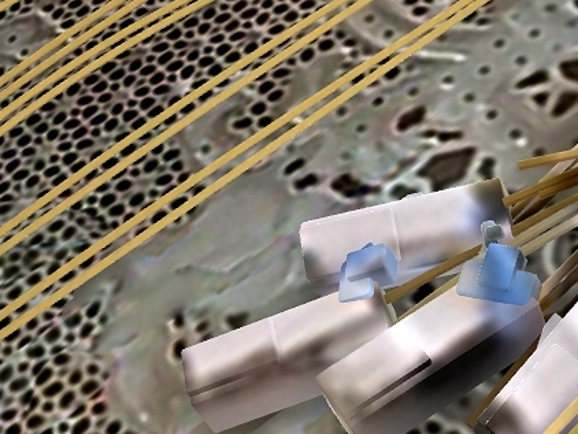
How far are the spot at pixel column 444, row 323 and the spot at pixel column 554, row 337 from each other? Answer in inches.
Around 0.6 in, point to point.

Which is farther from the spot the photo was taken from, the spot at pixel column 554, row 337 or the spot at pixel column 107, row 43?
Farther: the spot at pixel column 107, row 43

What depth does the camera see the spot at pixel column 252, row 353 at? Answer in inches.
The camera is 7.9 in from the spot at pixel column 252, row 353.

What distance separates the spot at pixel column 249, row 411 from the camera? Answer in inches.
Its depth is about 8.0 in.

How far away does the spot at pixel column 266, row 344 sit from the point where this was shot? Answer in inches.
Somewhere near 7.9 in.

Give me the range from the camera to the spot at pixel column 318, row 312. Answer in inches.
Approximately 8.0 in.

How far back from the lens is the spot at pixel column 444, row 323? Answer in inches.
The spot at pixel column 444, row 323 sits about 7.5 in away.

